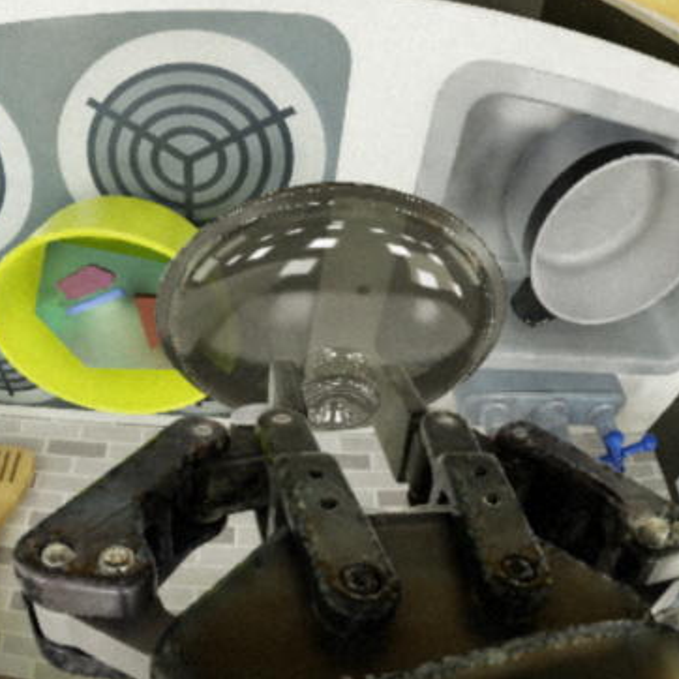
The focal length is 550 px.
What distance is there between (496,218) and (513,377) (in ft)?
0.33

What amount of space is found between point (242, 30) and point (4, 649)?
337mm

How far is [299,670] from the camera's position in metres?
0.06

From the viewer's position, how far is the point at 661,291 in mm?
324

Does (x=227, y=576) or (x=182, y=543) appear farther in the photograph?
(x=182, y=543)

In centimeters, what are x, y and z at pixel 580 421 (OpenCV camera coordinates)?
(17.3, 5.6, 36.6)

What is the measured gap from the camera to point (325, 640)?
69 millimetres

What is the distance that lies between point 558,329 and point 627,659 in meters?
0.34

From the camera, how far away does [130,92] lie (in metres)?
0.20

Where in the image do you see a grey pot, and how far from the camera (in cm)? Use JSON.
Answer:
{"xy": [573, 214], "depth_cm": 34.0}

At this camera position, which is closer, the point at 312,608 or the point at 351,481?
the point at 312,608

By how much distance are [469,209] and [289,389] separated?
0.23 m

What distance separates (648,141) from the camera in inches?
10.18

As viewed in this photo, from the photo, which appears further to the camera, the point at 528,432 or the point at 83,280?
the point at 83,280

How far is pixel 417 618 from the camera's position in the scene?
0.245ft

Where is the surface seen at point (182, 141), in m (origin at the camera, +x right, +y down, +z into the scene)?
(-0.064, -0.084, 0.215)

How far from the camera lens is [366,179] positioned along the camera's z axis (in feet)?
0.79

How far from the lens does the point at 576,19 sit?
1.673 ft
